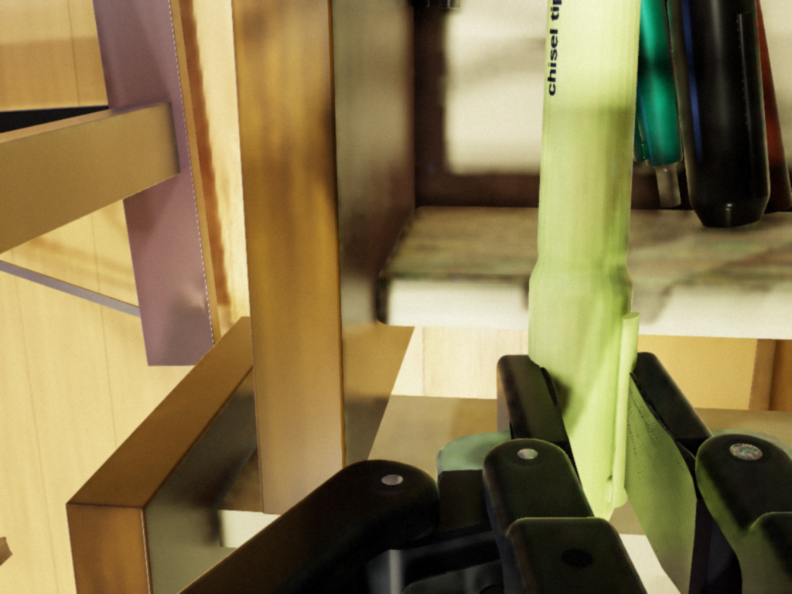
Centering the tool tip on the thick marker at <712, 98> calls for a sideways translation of 42 millimeters to the right.
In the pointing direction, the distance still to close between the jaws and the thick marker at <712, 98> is 67 millimeters.
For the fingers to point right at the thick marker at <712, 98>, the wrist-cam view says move up.
